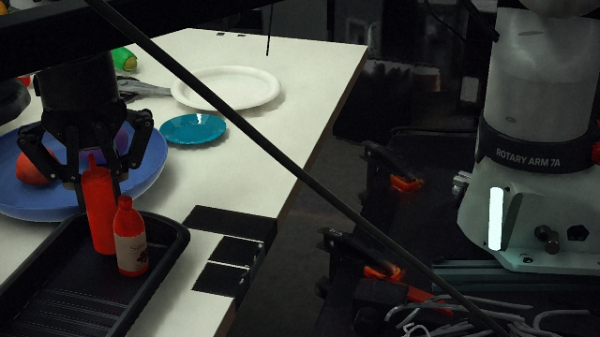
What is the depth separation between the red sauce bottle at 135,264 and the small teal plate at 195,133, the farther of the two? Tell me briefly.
Approximately 300 millimeters.
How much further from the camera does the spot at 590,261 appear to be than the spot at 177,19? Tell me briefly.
That's about 461 millimeters.
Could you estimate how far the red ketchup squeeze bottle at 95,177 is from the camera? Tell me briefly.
Approximately 757 millimeters.
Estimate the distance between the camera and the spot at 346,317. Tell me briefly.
The spot at 346,317 sits about 789 millimeters away.
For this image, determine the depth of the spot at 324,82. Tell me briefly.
About 1232 millimeters.
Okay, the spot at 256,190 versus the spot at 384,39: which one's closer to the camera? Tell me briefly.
It's the spot at 256,190.
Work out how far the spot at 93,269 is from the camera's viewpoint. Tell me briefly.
Estimated at 794 millimeters.
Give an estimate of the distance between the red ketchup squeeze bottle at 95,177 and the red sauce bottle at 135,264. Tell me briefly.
102 millimeters
